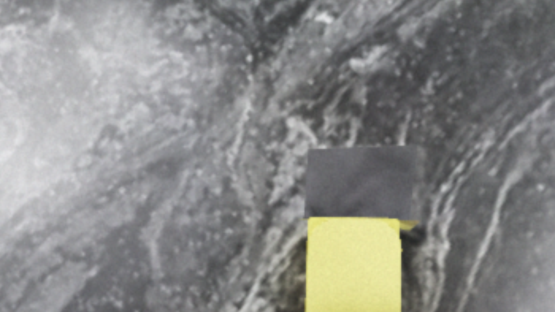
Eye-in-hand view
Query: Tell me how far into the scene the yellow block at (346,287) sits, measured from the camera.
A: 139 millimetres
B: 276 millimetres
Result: A
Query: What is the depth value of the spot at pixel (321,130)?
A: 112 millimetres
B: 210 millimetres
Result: B
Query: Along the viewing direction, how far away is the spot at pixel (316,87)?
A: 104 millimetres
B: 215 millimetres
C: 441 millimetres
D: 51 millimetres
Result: B
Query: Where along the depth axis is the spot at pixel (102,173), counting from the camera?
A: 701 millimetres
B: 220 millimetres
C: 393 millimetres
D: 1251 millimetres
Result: B
